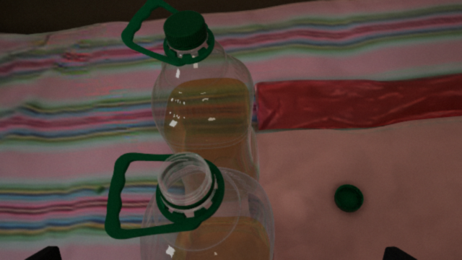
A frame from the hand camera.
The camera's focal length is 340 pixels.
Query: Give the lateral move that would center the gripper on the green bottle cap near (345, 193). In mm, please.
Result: 176 millimeters to the right
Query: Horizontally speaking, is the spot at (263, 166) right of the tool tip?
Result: yes
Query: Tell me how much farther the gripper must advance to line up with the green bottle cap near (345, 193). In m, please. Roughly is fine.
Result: roughly 0.34 meters
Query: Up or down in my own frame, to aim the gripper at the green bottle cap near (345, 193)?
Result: down
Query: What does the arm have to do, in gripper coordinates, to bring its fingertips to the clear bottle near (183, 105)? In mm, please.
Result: 44 millimeters to the left / 42 millimeters down / 252 millimeters forward
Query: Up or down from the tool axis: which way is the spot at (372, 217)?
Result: down
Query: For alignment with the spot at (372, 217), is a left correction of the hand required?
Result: no
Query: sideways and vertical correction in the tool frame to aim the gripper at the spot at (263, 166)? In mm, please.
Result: 58 millimeters to the right / 200 millimeters down
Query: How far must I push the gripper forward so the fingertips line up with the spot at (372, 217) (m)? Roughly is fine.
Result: roughly 0.31 meters
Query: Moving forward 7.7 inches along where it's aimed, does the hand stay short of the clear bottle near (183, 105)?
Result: yes
